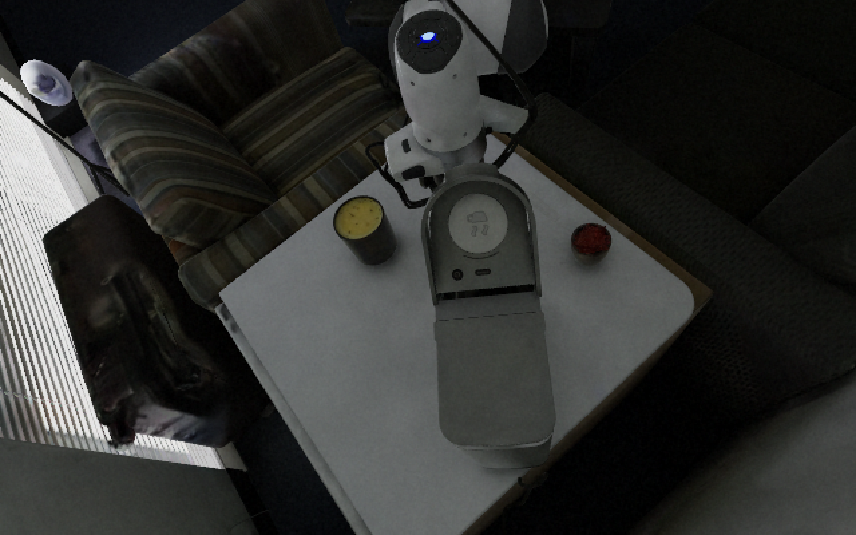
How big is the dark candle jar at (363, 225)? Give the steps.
True size ≈ 12.6 cm
Opposite edges: (345, 201), (389, 258)
Apparent size = √((389 − 345)² + (258 − 201)²) = 72 px
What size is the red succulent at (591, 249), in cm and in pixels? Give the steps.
True size ≈ 6.8 cm
Opposite edges: (591, 223), (591, 266)
Apparent size = 266 − 223 = 43 px
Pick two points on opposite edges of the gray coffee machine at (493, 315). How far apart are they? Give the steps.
True size ≈ 10.8 cm
Opposite edges: (436, 321), (542, 311)
Apparent size = √((542 − 436)² + (321 − 311)²) = 106 px
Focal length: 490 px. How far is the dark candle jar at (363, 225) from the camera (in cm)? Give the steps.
Depth = focal length × true size ÷ apparent size = 490 × 12.6 ÷ 72 = 85.8 cm
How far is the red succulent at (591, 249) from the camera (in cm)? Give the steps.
Depth = focal length × true size ÷ apparent size = 490 × 6.8 ÷ 43 = 77.5 cm
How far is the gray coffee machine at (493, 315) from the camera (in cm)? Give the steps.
Depth = focal length × true size ÷ apparent size = 490 × 10.8 ÷ 106 = 49.9 cm
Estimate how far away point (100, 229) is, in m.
1.34
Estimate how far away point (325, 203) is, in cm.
105.1
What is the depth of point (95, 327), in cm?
119.7
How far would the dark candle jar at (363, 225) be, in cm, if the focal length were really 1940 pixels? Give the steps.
Depth = focal length × true size ÷ apparent size = 1940 × 12.6 ÷ 72 = 339.5 cm
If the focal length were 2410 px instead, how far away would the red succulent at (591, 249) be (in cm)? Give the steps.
Depth = focal length × true size ÷ apparent size = 2410 × 6.8 ÷ 43 = 381.1 cm
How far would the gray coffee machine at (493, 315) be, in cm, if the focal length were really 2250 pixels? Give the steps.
Depth = focal length × true size ÷ apparent size = 2250 × 10.8 ÷ 106 = 229.2 cm
